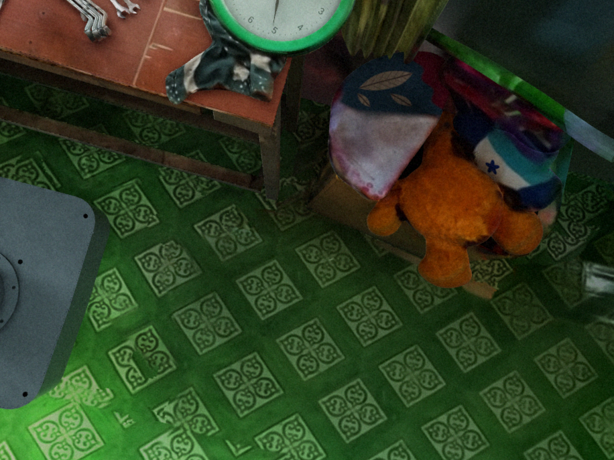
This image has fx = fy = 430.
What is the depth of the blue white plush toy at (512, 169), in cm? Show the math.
Physical span ≈ 25.3 cm
Endpoints: (459, 145), (561, 191)
Apparent span = √((561 − 459)² + (191 − 145)²) = 112 px
Distance = focal length × physical span / apparent span = 430 × 25.3 / 112 = 97.1 cm
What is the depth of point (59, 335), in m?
1.11
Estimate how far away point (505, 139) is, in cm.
97.8
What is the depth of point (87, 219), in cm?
116.0
